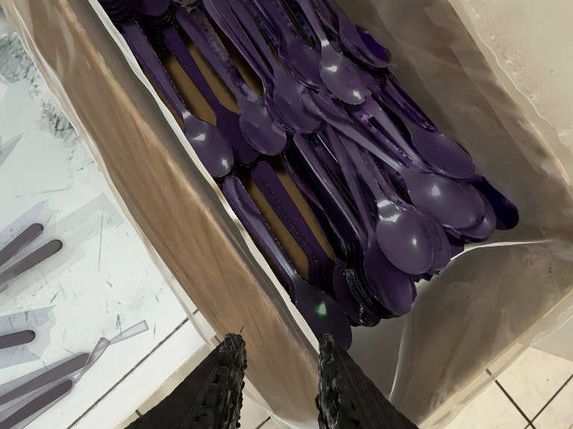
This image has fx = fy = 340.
**Order the wrapped spoon at (66,229) and the bare spoon at (454,211) by distance to the camera: which is closest?**
bare spoon

**distance from camera to the spot at pixel (229,27), in millimeters? Number only.**
278

**Tell me the distance from the viewpoint to the spot at pixel (367,53). [millimeters] Number only.**
271

**What's the z-distance of the spot at pixel (465,164) from the camera, in millimeters? Number only.**
251

**Is the spot at pixel (252,185) further back in the scene than the spot at pixel (320,223)?**
yes

**Measure the straight-line distance from the bare spoon at (454,211) to the spot at pixel (465,164). [millimeters] Number only.**
36

